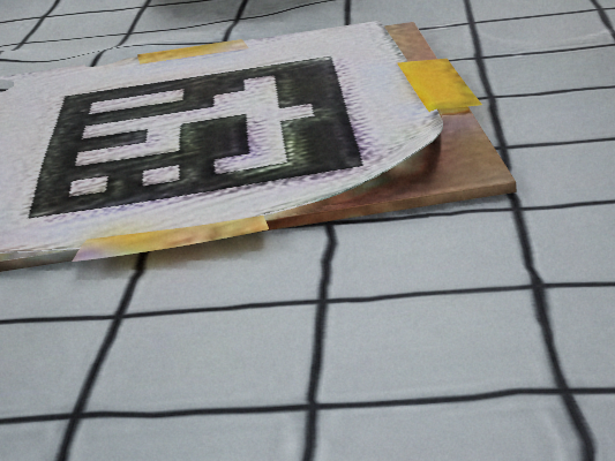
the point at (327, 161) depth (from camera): 29cm
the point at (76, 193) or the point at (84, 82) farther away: The point at (84, 82)
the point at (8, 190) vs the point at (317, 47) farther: The point at (317, 47)
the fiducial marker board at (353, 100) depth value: 33cm
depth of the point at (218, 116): 33cm
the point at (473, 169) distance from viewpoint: 28cm
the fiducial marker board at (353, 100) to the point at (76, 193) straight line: 9cm
